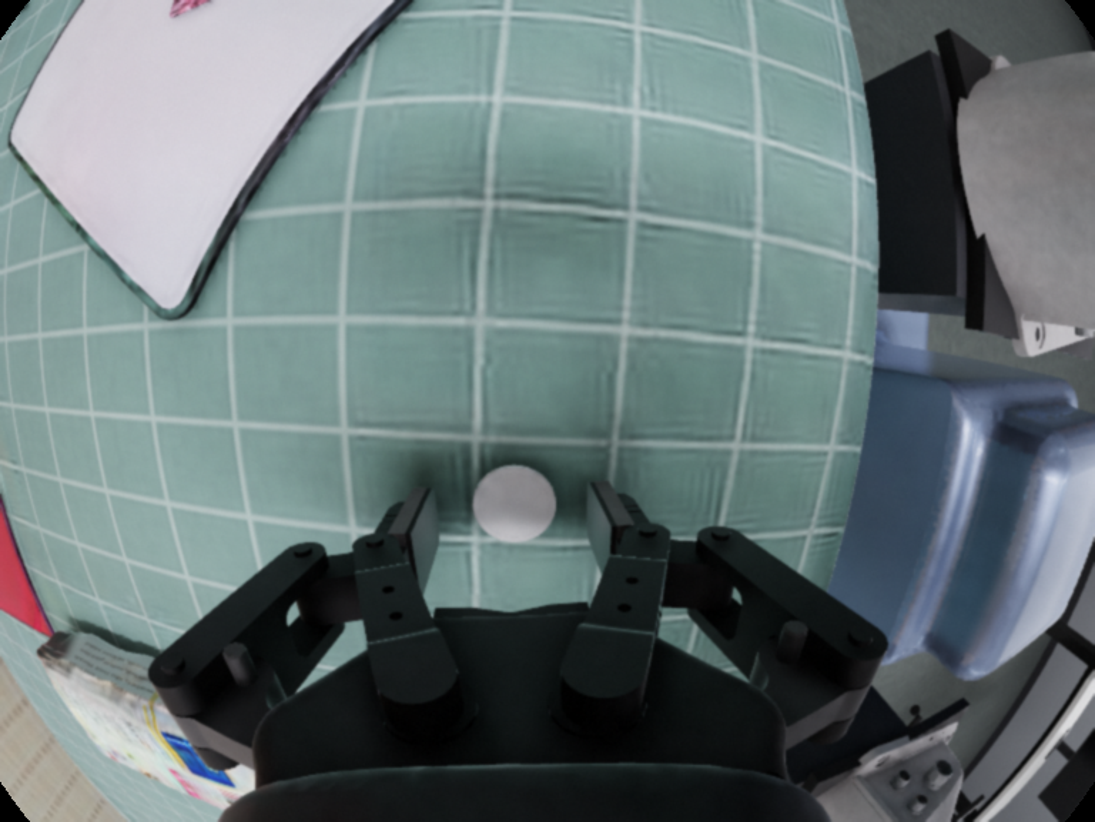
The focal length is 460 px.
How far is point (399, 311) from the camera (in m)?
0.141
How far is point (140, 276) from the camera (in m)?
0.123
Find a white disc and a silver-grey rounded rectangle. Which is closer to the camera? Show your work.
White disc: at (528, 495), depth ≈ 15.4 cm
Silver-grey rounded rectangle: at (174, 163), depth ≈ 11.5 cm
Compare the depths: 11.5 < 15.4
Closer: silver-grey rounded rectangle
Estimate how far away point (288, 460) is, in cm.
14.9
